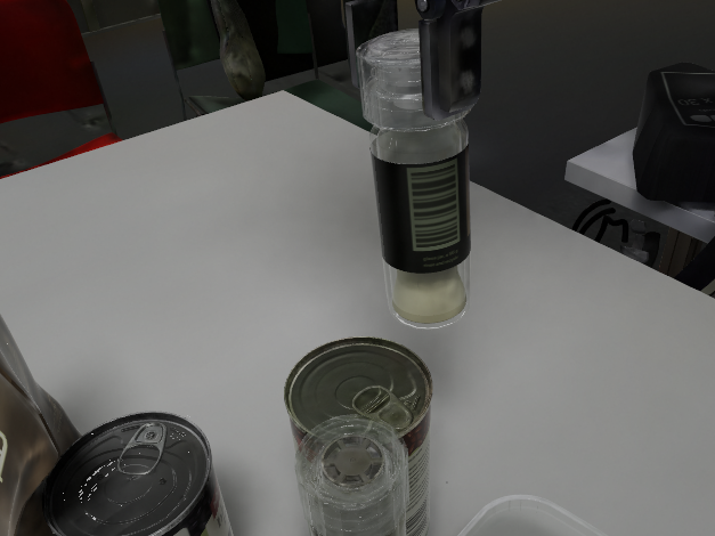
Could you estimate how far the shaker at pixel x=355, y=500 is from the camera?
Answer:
The camera's distance to the shaker at pixel x=355, y=500 comes out to 26 cm.
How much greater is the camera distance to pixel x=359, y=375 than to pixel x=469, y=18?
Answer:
Pixel x=359, y=375 is farther from the camera than pixel x=469, y=18 by 11 cm.
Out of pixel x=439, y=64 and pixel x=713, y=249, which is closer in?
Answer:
Of pixel x=439, y=64 and pixel x=713, y=249, the lower depth value goes to pixel x=439, y=64.
